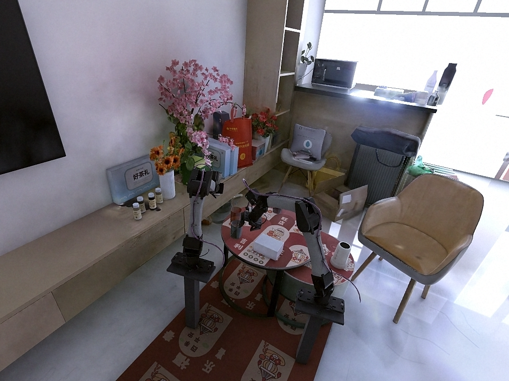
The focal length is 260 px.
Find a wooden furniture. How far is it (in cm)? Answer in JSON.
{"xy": [96, 275], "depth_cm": 128.5}
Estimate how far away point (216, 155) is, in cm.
205.6
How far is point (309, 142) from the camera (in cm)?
271.1
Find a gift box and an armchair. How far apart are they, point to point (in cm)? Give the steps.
Gift box: at (135, 179), depth ≈ 171.4 cm
Armchair: at (431, 206), depth ≈ 168.8 cm
Gap in the image plane ≈ 195.0 cm
Depth gap = 171.4 - 168.8 = 2.6 cm
Distance = sqrt(gap in the image plane^2 + depth gap^2) = sqrt(195.0^2 + 2.6^2) = 195.0 cm
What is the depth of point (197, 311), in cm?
140.8
